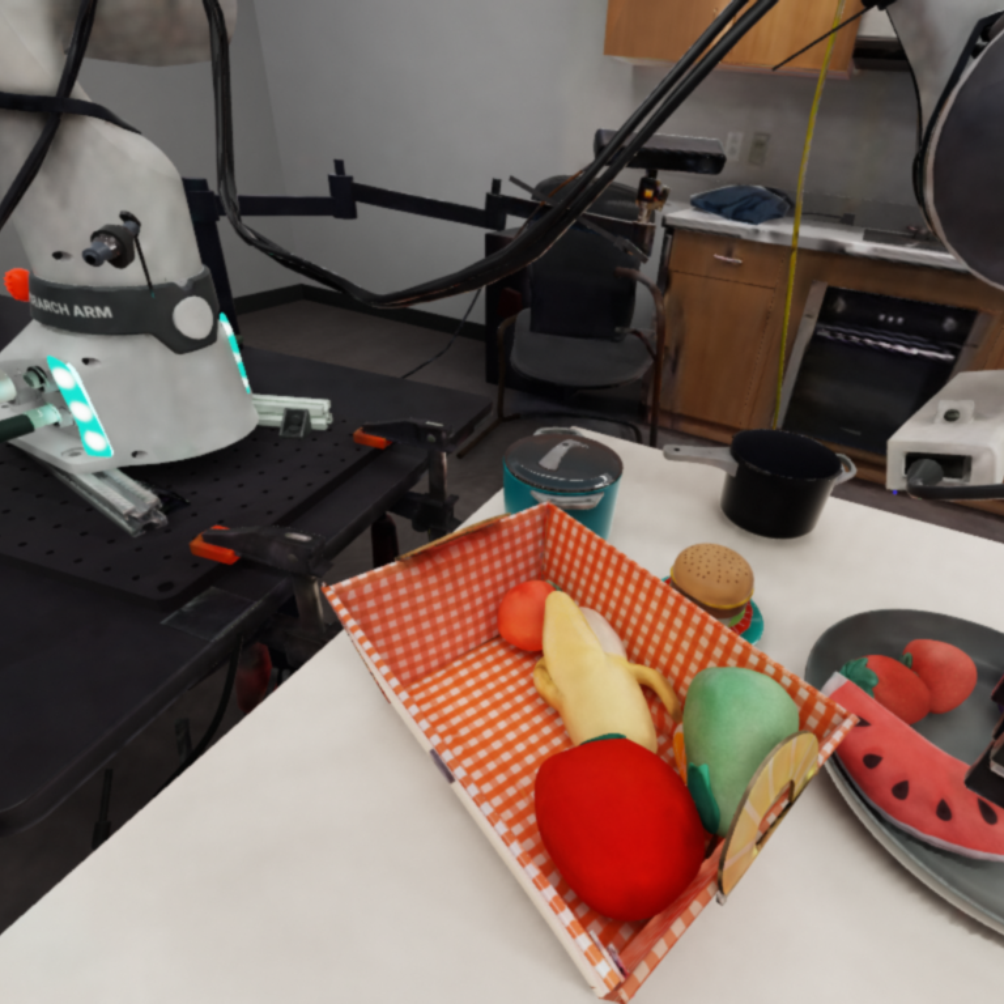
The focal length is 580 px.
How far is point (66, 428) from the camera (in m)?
0.488
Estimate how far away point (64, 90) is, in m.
0.357
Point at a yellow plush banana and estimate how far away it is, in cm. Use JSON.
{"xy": [594, 672], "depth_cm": 35.8}
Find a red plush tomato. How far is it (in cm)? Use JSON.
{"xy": [635, 846], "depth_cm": 26.1}
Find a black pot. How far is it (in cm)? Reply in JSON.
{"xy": [791, 485], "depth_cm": 57.0}
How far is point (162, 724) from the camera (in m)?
1.203
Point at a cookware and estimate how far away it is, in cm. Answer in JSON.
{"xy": [560, 469], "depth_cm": 52.2}
